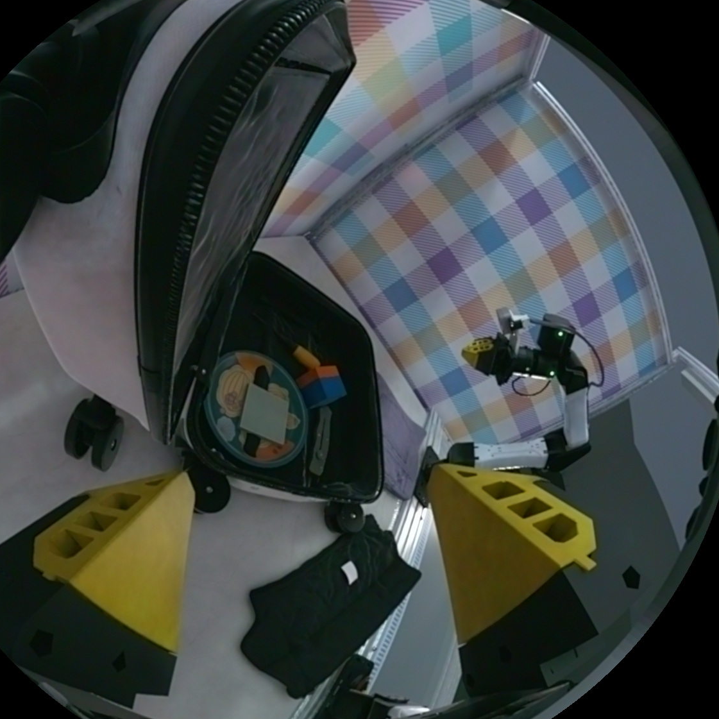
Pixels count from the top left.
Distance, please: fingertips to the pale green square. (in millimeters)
345 millimetres
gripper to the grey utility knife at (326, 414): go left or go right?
Right
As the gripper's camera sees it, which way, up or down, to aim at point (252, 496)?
Down
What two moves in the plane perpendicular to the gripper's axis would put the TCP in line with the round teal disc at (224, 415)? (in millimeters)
Left 114 millimetres, down 147 millimetres
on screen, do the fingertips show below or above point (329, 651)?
Above
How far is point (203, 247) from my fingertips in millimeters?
144 millimetres
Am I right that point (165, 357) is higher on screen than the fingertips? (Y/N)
Y
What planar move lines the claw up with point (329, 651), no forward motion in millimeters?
Right 21 millimetres, down 402 millimetres
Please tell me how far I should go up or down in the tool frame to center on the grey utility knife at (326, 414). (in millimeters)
Down 222 millimetres
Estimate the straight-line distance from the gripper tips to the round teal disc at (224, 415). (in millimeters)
317 millimetres
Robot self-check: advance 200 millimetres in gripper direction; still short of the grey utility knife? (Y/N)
Y
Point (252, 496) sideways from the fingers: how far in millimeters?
Left 80 millimetres
